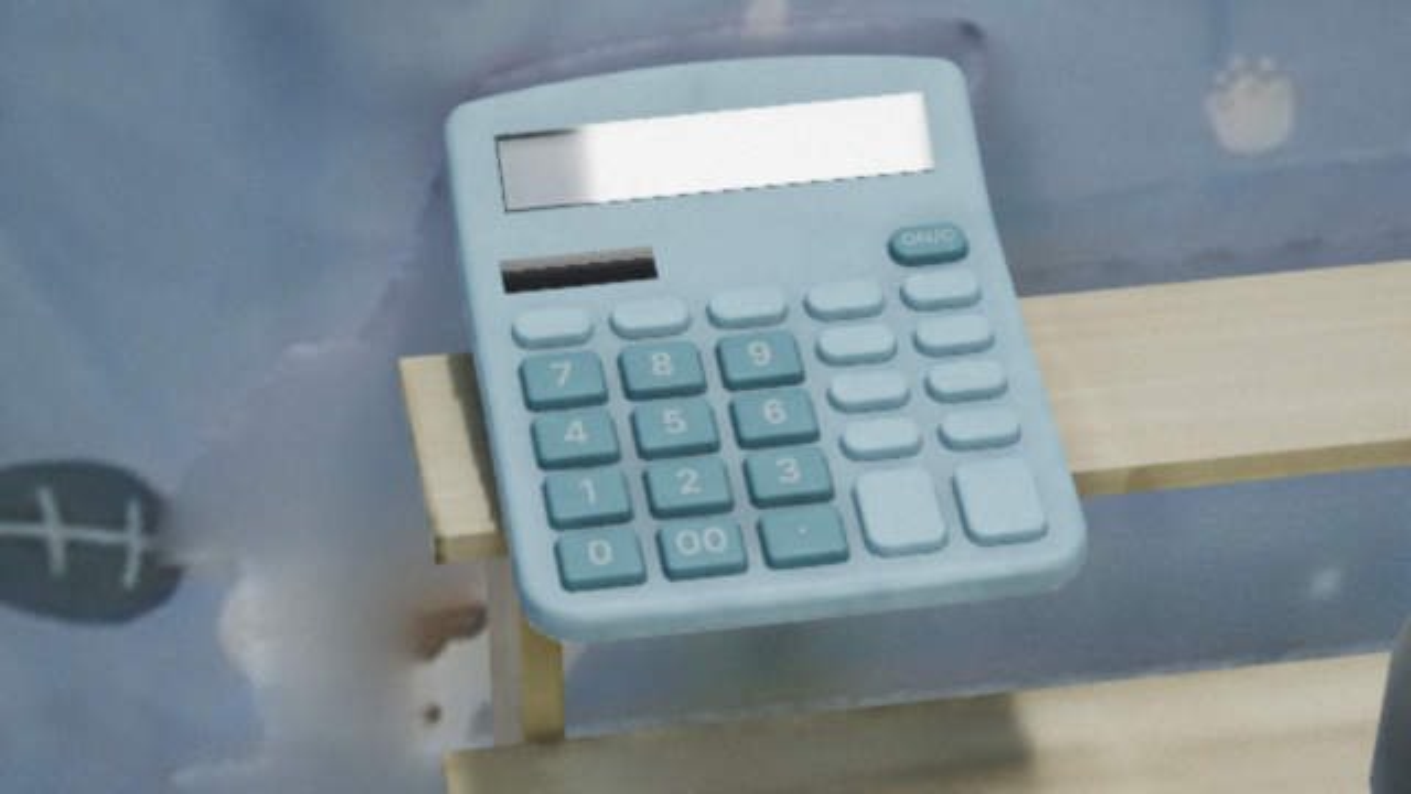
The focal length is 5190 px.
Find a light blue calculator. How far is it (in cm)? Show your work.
Position in the image: (808, 448)
Opposite edges: (476, 376), (1020, 308)
Apparent size = sqrt((1020 - 476)**2 + (376 - 308)**2) = 548 px
Physical size ~ 12.2 cm
Distance = focal length * physical size / apparent size = 5190 * 12.2 / 548 = 115.5 cm
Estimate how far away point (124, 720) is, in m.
1.25
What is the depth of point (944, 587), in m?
1.10
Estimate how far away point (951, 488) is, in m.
1.11
